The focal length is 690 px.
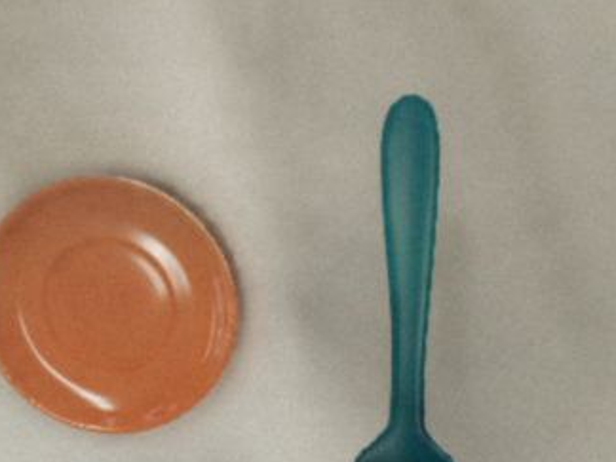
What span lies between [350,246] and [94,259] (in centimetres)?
9.5

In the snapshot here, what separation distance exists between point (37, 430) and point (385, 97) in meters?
0.185

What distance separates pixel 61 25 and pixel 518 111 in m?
0.162

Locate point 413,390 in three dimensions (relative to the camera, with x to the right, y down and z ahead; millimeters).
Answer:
(22, 35, 152)

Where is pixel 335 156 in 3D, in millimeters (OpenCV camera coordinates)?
(9, -26, 250)

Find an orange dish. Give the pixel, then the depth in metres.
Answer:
[61,316], 0.254 metres

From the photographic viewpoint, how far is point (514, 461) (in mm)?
262

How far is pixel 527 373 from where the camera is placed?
0.258m

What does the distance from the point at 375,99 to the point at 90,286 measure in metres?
0.123

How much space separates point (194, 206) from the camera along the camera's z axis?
253 millimetres

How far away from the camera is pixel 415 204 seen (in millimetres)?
155

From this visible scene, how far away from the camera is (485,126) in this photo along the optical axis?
0.248 m

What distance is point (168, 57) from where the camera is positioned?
24.7cm

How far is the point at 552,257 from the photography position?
0.253 metres

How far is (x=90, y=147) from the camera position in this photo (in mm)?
251
